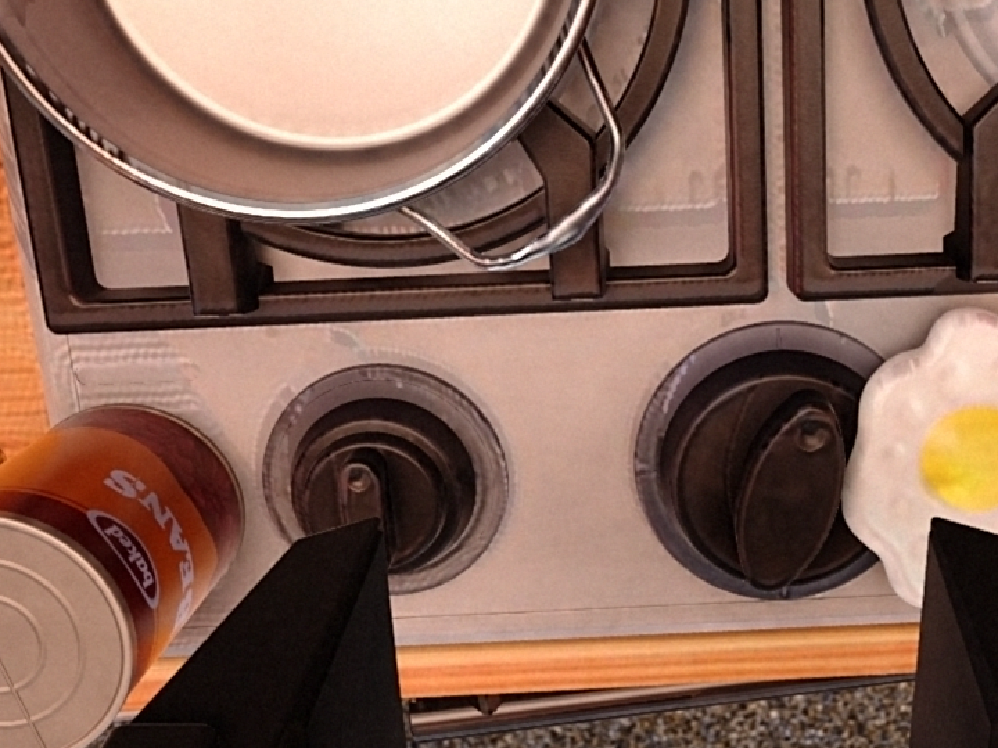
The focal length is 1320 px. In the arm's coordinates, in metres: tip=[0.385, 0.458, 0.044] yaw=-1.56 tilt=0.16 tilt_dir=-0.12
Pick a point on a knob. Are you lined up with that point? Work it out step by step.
Knob: at (768, 437)
Where the gripper would land: (655, 346)
Offset right in the image ≈ 0.021 m
Offset up in the image ≈ -0.011 m
Image right, in the arm's axes = (cos(yaw), sin(yaw)) = (cos(-1.56), sin(-1.56)) = (0.011, -1.000)
Image up, in the arm's axes = (-sin(yaw), cos(yaw)) = (1.000, 0.011)
Move = offset right × image right + offset up × image up = 0.021 × (0.011, -1.000) + (-0.011) × (1.000, 0.011) = (-0.011, -0.021) m
Target = tip + move = (0.385, 0.458) + (-0.011, -0.021) = (0.374, 0.437) m
Length of the move = √((-0.011)² + (-0.021)²) = 0.024 m
Lined up (within 0.02 m)? 0.024 ≥ 0.02, so no
